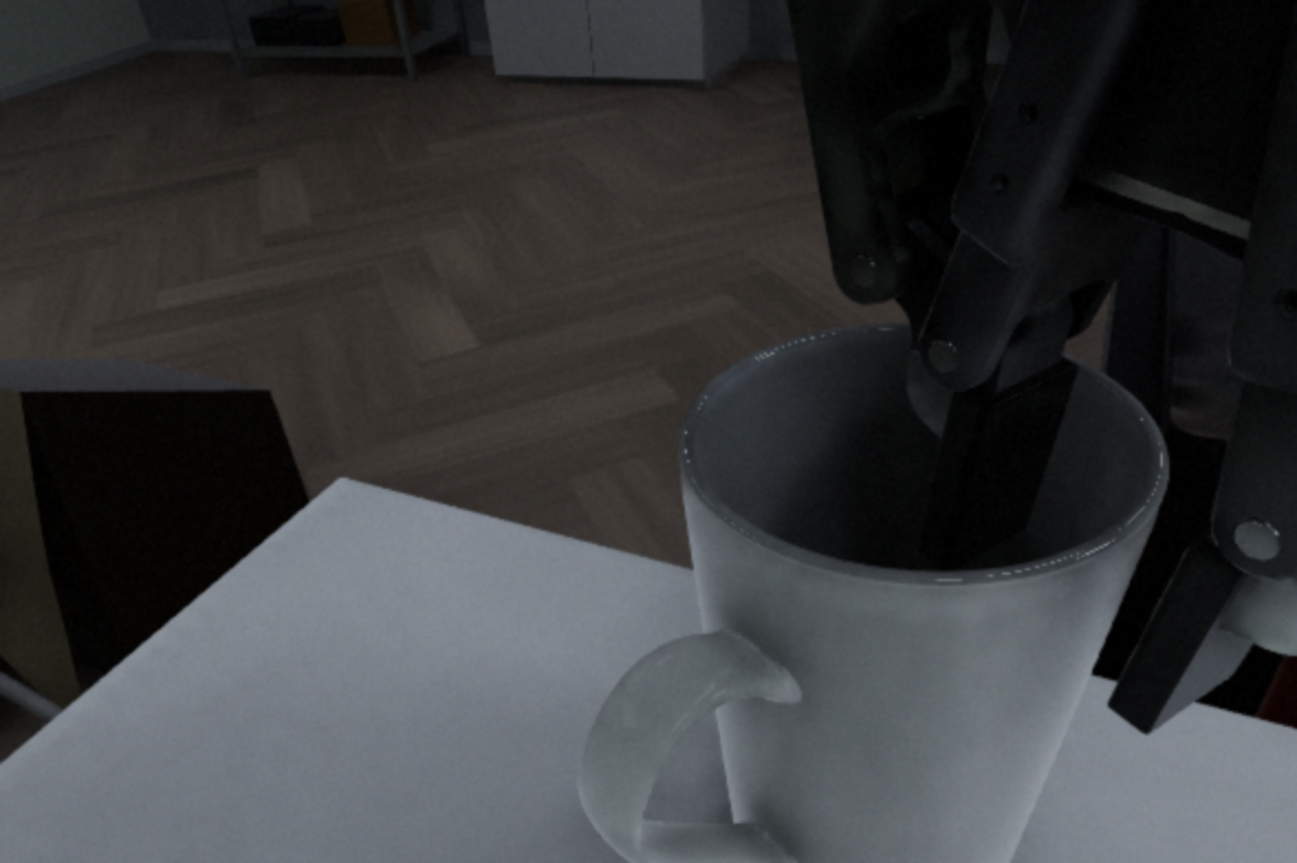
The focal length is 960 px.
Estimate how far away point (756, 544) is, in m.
0.158
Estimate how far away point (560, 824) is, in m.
0.270
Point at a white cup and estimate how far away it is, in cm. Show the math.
Pixel: (875, 771)
Edge pixels: (691, 551), (1081, 695)
Size in pixels = sqrt((1081 - 691)^2 + (695 - 551)^2) = 416 px
True size ≈ 7.4 cm
Depth = focal length * true size / size in pixels = 960 * 7.4 / 416 = 17.1 cm
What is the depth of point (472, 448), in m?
1.781
